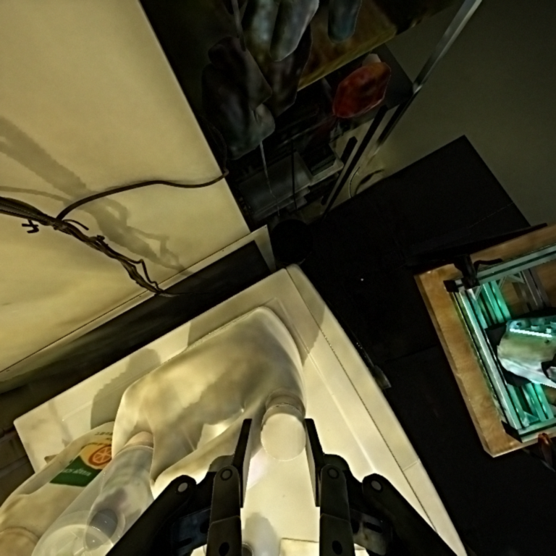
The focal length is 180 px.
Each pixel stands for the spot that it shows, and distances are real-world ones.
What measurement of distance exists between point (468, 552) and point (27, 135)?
201.5 cm

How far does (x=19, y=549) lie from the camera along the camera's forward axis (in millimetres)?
196

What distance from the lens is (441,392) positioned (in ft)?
4.363

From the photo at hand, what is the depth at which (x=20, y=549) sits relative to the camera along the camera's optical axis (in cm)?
19.6

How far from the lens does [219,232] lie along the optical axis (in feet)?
1.160

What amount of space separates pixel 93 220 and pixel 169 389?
0.189 meters

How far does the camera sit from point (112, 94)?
0.114 metres

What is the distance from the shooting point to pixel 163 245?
0.293 m

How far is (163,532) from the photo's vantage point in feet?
0.235

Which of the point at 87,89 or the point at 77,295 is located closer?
the point at 87,89

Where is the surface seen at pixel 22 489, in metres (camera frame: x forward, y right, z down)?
(0.259, -0.360, 0.298)

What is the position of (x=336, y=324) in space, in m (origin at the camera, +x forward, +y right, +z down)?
(0.385, 0.122, 0.097)

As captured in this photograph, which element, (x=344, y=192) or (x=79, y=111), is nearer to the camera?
(x=79, y=111)

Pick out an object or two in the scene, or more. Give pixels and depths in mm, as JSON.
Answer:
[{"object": "small white screw cap", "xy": [284, 430], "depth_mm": 130}]

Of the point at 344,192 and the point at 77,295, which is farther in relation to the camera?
the point at 344,192

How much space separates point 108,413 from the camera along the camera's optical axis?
38.2 centimetres

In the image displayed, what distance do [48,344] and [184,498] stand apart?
0.586 metres

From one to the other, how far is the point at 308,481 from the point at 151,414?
1.210ft
